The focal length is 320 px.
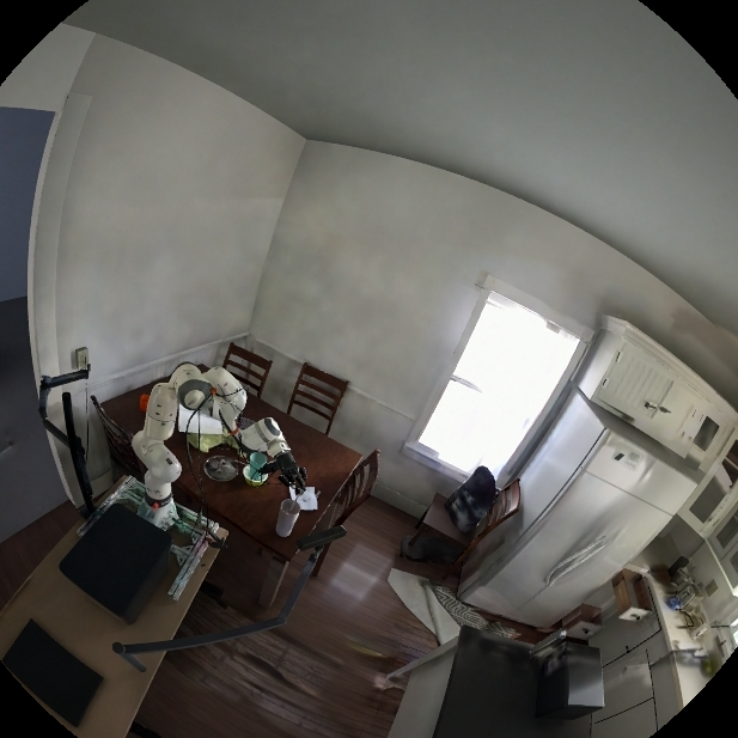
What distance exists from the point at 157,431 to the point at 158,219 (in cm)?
127.5

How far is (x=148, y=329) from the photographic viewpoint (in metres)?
1.708

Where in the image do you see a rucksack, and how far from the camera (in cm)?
[475, 491], 205.1 cm

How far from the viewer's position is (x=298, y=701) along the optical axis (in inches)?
40.16

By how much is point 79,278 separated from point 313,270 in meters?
1.742

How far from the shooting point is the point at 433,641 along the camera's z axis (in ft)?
5.263

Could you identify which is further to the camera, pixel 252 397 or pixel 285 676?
pixel 252 397

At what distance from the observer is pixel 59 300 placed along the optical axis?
3.328 ft

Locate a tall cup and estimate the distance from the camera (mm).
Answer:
(292,516), 1243 mm

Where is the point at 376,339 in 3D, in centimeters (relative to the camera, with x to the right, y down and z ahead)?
(5.5, -23.0, 244.9)

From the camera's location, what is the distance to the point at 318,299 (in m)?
2.524

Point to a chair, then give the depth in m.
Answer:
(262, 363), 2.458 m

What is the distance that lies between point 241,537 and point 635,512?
2.629 metres

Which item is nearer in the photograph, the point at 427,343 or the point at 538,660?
the point at 538,660

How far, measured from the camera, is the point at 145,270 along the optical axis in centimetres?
149.0

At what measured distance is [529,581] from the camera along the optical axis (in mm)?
1671

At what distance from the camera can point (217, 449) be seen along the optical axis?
1651 mm

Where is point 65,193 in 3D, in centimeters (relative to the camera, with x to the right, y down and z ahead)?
(-134.7, -79.4, 79.8)

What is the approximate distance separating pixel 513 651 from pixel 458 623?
1.044 m
